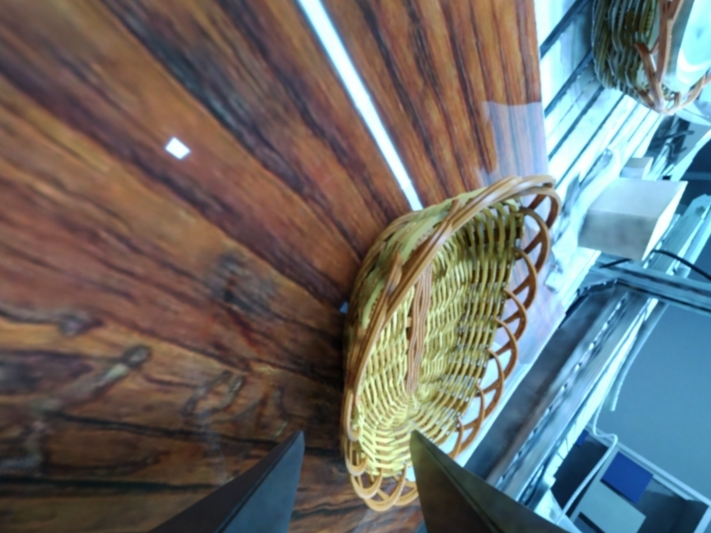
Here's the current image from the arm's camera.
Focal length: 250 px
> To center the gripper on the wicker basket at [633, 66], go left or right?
It's right for the wicker basket at [633, 66].
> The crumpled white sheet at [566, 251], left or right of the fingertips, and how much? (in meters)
Probably 0.225 m to the right.
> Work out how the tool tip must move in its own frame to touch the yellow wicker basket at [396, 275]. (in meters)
Move the gripper 0.013 m to the right, 0.073 m up and 0.008 m forward.
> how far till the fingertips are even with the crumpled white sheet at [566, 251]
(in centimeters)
18.4 cm more.
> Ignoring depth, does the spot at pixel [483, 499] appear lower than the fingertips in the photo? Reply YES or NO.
YES.
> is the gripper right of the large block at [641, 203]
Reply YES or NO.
NO.
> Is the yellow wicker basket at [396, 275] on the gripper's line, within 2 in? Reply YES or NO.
NO.
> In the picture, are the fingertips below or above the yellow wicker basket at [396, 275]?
In the picture, the fingertips are below the yellow wicker basket at [396, 275].
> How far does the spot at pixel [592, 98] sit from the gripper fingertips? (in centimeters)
The gap is 31.9 cm.
